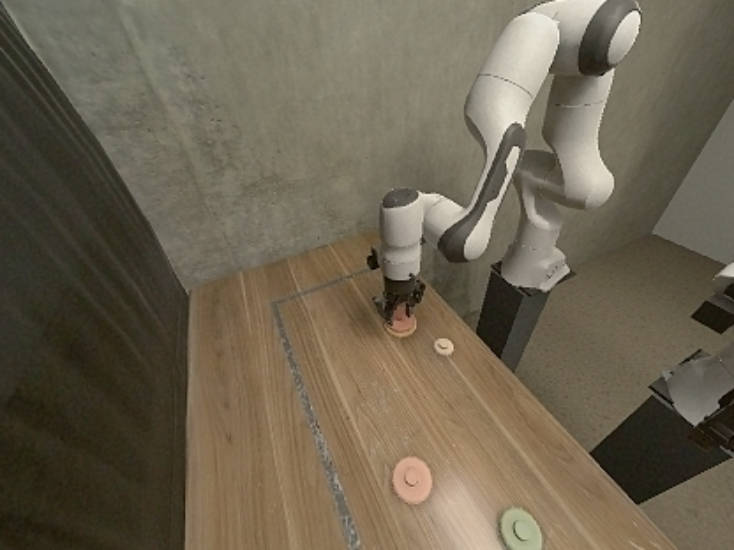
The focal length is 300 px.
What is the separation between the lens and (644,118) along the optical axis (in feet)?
5.215

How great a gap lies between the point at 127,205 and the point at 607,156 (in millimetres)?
2216

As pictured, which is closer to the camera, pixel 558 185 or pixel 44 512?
pixel 44 512

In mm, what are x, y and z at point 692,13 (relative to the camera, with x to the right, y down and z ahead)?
(1493, -1199, 1298)

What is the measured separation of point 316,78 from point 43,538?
39.96 inches

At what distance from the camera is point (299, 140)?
93.9 cm

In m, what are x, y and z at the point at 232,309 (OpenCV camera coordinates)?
(-0.428, 0.109, 0.964)

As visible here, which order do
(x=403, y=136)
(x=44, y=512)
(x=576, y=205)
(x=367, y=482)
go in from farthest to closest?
(x=403, y=136) → (x=576, y=205) → (x=367, y=482) → (x=44, y=512)

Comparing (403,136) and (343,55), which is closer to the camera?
(343,55)

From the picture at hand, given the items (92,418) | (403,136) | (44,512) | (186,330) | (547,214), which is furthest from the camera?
(403,136)

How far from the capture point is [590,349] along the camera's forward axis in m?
1.716

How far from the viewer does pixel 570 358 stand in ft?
5.526

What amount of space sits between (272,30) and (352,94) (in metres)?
0.264

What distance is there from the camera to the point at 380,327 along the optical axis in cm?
86.4

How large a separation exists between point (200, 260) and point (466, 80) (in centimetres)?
113.8

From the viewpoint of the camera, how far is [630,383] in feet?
5.089

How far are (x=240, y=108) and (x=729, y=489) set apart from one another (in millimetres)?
2294

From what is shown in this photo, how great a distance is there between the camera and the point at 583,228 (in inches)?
78.09

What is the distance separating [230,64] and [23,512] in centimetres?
90.5

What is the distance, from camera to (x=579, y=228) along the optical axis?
1964mm

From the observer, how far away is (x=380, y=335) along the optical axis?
840 mm

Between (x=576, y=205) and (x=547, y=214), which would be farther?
(x=547, y=214)

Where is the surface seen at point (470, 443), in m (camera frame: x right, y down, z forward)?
(0.215, 0.346, 0.618)
